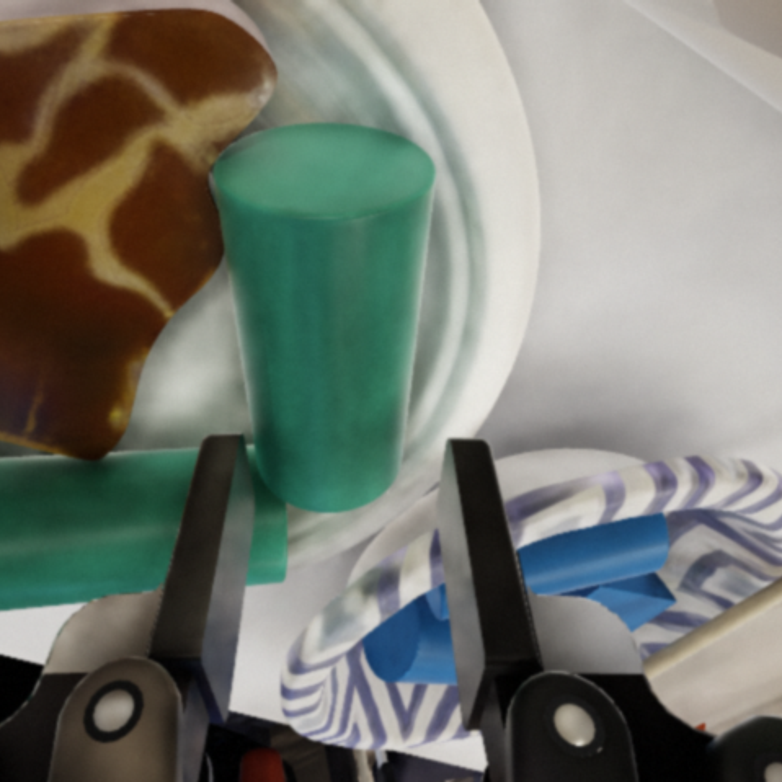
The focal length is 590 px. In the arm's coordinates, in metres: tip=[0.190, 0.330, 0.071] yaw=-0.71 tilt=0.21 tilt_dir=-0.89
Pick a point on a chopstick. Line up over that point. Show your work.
Chopstick: at (750, 609)
Going straight down, the gripper lands at: (321, 368)
Error right in the picture ≈ 0.105 m
Error up in the picture ≈ -0.069 m
Picture right, in the arm's axes = (cos(yaw), sin(yaw)) = (cos(-0.71), sin(-0.71)) = (0.758, -0.652)
Picture up, in the arm's axes = (-sin(yaw), cos(yaw)) = (0.652, 0.758)
Move = error right × picture right + error up × picture up = 0.105 × (0.758, -0.652) + (-0.069) × (0.652, 0.758) = (0.035, -0.121) m
Goal = tip + move = (0.190, 0.330) + (0.035, -0.121) = (0.225, 0.209) m
Length of the move = √(0.035² + (-0.121)²) = 0.126 m
Lined up already (within 0.02 m)? 0.126 ≥ 0.02, so no
